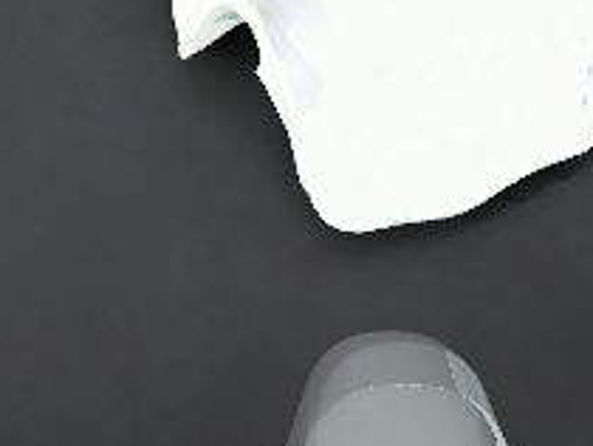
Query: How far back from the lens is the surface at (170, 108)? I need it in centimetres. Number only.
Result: 33.9
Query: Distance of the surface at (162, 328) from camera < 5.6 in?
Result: No.
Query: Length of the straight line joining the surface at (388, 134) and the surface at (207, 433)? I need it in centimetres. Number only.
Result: 14.7
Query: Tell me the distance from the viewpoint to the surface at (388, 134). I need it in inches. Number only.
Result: 11.3
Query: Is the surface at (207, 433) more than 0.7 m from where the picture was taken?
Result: No.
